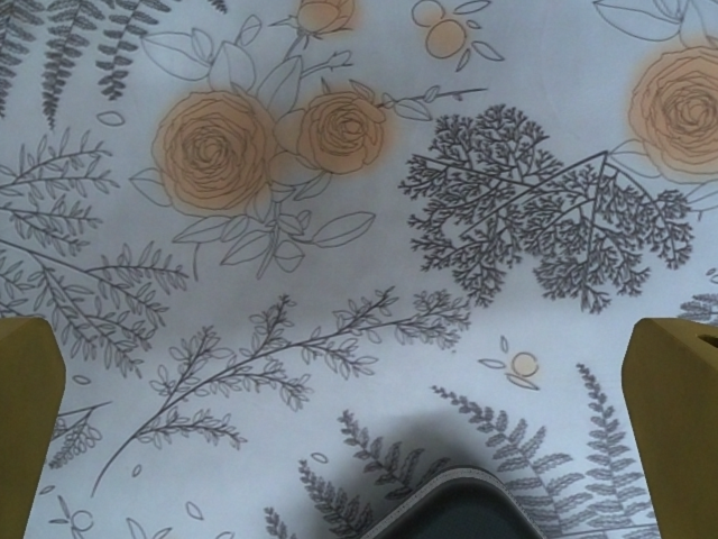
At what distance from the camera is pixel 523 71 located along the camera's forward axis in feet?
0.663

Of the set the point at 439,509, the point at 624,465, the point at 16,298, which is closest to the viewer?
the point at 439,509

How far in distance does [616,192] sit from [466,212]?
45mm

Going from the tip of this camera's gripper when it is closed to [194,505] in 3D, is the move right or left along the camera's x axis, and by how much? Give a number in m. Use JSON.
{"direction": "left", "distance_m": 0.049}

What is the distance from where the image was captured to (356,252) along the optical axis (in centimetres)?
20.5

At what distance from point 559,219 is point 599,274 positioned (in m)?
0.020

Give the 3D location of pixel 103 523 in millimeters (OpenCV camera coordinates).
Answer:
(-81, 80, 209)

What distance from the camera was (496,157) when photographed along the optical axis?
20.2 cm

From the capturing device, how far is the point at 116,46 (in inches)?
8.50

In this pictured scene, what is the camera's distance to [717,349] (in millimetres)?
83

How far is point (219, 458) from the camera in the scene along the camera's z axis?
0.675 feet

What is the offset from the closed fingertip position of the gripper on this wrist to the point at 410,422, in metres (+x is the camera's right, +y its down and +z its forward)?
(0.018, 0.035, 0.099)

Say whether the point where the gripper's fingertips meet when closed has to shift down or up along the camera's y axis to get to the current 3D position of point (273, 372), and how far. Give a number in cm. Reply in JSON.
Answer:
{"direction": "down", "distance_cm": 2.0}

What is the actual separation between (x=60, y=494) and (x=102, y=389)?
3.6cm

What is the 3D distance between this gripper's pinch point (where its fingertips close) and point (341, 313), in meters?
0.103

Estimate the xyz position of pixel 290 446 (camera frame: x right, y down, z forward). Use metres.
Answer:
(-0.021, 0.055, 0.204)

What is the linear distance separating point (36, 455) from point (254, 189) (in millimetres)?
126

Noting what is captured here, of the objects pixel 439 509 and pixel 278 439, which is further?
pixel 278 439

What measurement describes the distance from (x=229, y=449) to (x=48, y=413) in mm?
113

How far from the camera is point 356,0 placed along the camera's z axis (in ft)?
0.684

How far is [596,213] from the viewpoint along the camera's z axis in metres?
0.198

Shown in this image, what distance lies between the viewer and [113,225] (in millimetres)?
213

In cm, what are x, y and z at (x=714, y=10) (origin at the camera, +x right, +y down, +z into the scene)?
(10.6, -7.7, 19.7)

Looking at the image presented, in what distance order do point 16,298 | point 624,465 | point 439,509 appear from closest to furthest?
point 439,509
point 624,465
point 16,298

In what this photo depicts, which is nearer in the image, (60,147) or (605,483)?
(605,483)

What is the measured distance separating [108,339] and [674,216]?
0.179 metres

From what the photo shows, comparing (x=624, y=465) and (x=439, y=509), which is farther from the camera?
(x=624, y=465)
